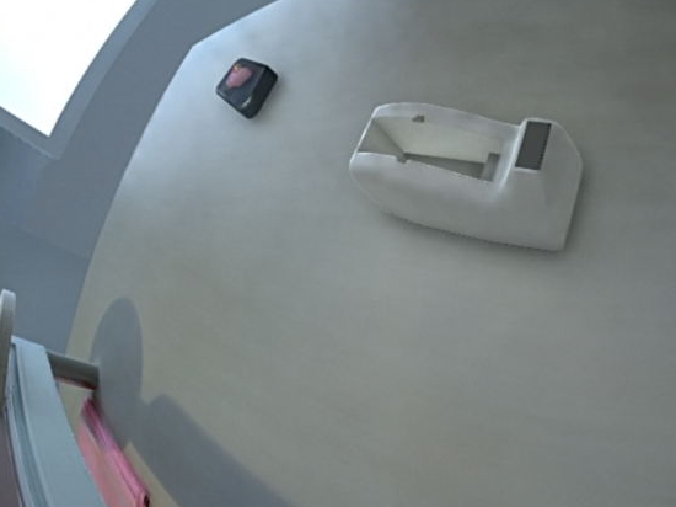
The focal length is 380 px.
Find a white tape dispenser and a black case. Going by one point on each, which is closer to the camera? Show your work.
White tape dispenser: pixel (433, 185), depth ~ 16.4 cm
Black case: pixel (253, 91), depth ~ 35.5 cm
Comparison: 16.4 < 35.5
Closer to the camera: white tape dispenser
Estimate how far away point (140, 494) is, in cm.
23.2
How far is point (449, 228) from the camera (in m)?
0.191
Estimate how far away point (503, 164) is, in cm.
15.5
